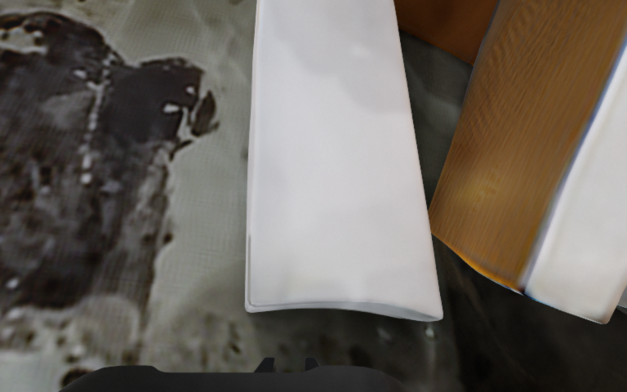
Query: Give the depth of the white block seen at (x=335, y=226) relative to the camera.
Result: 0.168m.
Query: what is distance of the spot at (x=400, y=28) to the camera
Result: 0.309m.
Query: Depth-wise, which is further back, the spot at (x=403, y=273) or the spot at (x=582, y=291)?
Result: The spot at (x=403, y=273).
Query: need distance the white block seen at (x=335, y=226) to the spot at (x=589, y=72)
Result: 0.111m.
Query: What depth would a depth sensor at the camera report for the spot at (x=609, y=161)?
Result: 0.112m.
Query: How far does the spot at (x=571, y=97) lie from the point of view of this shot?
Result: 0.127m.
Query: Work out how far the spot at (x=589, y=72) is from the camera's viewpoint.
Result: 0.122m.
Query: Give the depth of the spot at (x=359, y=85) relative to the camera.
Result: 0.206m.
